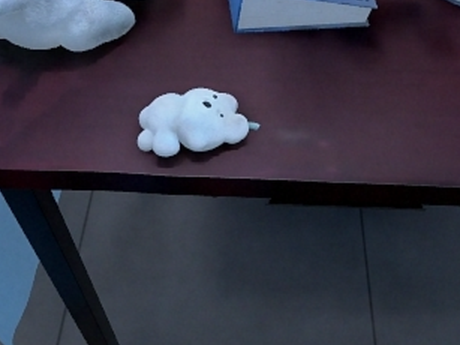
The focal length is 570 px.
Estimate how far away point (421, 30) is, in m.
0.509
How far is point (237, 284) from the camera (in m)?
1.153
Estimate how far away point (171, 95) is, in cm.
41.4
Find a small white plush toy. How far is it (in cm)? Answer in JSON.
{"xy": [185, 119], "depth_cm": 39.7}
